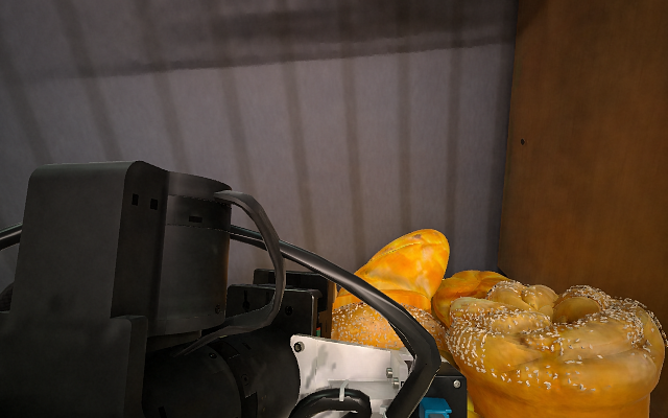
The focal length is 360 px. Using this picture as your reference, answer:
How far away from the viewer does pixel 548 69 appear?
1.055 ft

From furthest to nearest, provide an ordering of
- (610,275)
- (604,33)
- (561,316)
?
(610,275) → (604,33) → (561,316)

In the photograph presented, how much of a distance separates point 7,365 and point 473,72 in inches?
16.05

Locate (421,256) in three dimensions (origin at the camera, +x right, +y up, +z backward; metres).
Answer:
(0.085, -0.046, -0.351)

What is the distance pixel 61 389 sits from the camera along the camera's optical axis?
103 mm

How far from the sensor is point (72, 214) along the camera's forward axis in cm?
11.1

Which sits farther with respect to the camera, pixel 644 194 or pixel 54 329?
pixel 644 194

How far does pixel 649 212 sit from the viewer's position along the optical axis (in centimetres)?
23.9

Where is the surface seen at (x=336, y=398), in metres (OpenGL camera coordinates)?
(0.001, -0.091, -0.172)

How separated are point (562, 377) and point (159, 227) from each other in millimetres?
209

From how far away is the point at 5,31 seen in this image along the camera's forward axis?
0.28m

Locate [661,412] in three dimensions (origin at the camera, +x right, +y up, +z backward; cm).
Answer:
(22.7, -14.1, -24.8)

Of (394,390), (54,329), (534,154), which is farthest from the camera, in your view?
(534,154)

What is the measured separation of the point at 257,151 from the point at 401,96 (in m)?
0.16

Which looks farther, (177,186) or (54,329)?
(177,186)

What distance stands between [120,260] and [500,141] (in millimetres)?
406

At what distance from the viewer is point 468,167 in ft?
1.35

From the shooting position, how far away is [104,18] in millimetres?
292

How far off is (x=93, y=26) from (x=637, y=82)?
40.6 centimetres

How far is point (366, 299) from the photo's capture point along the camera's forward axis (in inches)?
5.95

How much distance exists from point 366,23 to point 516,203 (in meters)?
0.25

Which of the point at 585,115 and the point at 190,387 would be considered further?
the point at 585,115

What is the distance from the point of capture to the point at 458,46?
362 mm
